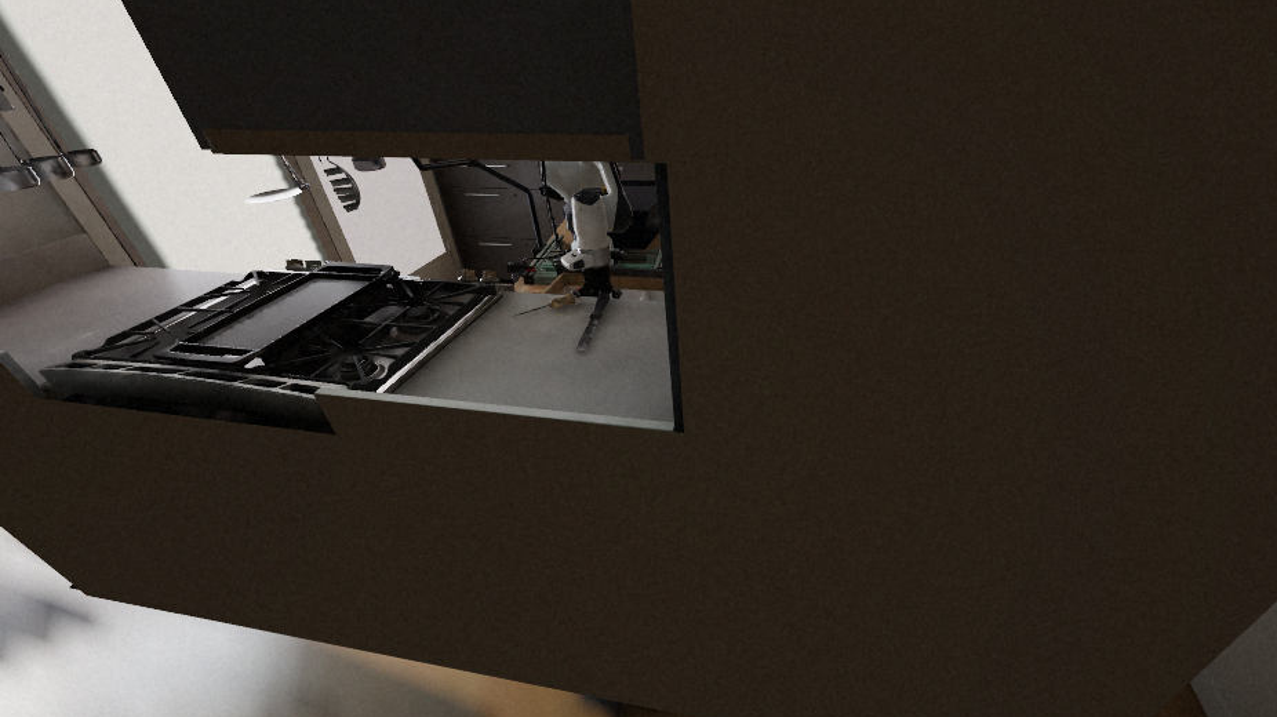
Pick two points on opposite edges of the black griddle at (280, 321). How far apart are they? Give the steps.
Physical size ≈ 51.2 cm
Edges: (200, 363), (389, 264)
Size in pixels = √((389 − 200)² + (363 − 264)²) = 213 px
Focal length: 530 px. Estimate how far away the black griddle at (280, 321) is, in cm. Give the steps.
Depth = focal length × physical size ÷ size in pixels = 530 × 51.2 ÷ 213 = 127.4 cm
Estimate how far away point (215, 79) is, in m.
0.64
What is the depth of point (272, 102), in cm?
64.8
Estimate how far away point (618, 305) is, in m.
1.44
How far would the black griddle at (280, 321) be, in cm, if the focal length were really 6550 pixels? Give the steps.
Depth = focal length × physical size ÷ size in pixels = 6550 × 51.2 ÷ 213 = 1574.5 cm
